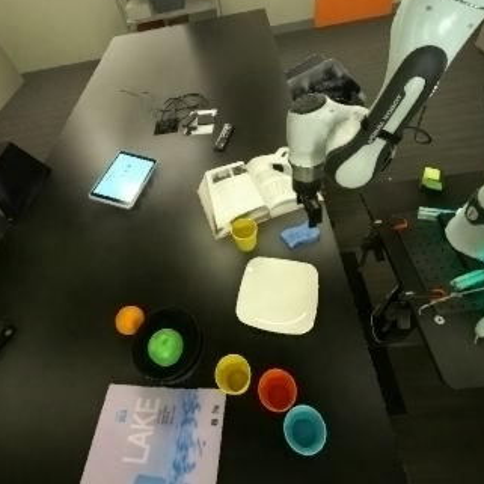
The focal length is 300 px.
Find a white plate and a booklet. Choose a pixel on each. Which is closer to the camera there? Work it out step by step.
White plate: pixel (293, 294), depth: about 82.4 cm
Booklet: pixel (150, 438), depth: about 66.3 cm
Depths: 66.3 < 82.4
Closer to the camera: booklet
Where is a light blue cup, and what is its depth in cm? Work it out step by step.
Position in the image: (305, 431)
Edges: (283, 430), (325, 430)
Size in the image = 325 - 283 = 42 px
True size: about 8.1 cm
Depth = focal length * true size / size in the image = 300 * 8.1 / 42 = 57.9 cm
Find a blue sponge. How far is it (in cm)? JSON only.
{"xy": [297, 238], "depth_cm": 91.7}
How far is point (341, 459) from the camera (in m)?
0.599
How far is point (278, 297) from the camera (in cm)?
82.7
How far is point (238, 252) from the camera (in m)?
0.942
